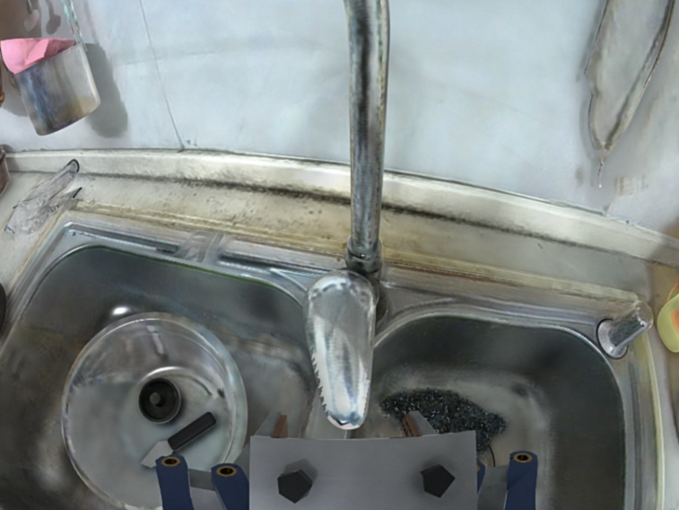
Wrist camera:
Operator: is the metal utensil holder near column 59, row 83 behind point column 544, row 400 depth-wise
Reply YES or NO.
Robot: NO
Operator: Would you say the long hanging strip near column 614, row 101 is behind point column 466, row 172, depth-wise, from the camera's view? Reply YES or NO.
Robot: NO
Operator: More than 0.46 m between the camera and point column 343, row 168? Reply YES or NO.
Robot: NO
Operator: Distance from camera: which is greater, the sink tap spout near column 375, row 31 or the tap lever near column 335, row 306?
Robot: tap lever
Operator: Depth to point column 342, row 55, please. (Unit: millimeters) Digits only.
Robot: 267
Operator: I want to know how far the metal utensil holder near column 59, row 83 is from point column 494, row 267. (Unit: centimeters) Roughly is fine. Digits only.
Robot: 51
